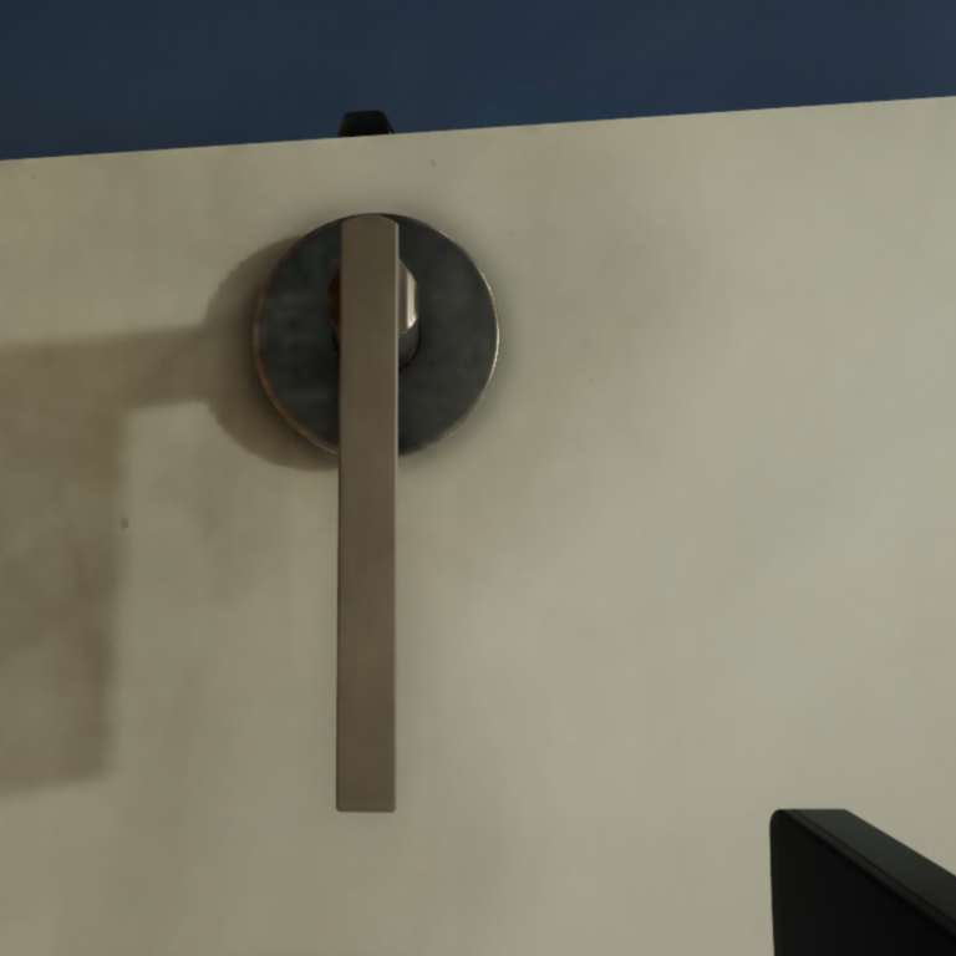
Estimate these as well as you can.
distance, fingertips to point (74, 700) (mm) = 152
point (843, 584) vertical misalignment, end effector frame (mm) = up: 23
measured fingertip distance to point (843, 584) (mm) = 183
